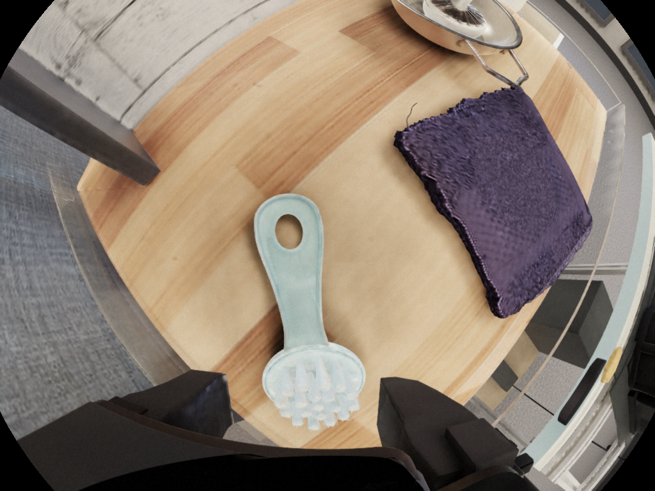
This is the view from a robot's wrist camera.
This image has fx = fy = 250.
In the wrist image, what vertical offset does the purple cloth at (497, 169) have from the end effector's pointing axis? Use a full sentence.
In the wrist view, the vertical jog that puts the tool tip in line with the purple cloth at (497, 169) is 3.6 inches up.
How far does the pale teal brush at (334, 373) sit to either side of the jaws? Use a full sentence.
Taken left-right from the claw, the pale teal brush at (334, 373) is located 0.4 inches to the right.
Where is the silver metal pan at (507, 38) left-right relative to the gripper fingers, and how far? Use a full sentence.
The left/right gap between the gripper fingers and the silver metal pan at (507, 38) measures 5.1 inches to the right.
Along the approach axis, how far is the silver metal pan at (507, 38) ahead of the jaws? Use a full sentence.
Depth-wise, along the approach, the silver metal pan at (507, 38) lies in front of the fingers by 0.5 inches.
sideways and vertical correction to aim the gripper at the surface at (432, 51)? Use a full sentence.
To aim the arm at the surface at (432, 51), jog it 2.9 inches to the right and 7.0 inches up.
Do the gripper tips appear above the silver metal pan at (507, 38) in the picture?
No.
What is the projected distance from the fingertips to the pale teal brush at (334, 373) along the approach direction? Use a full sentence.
In the pointing direction, the distance still to close between the jaws and the pale teal brush at (334, 373) is 0.4 inches.
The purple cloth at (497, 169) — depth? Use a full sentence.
The estimated depth of the purple cloth at (497, 169) from the camera is 4.0 inches.
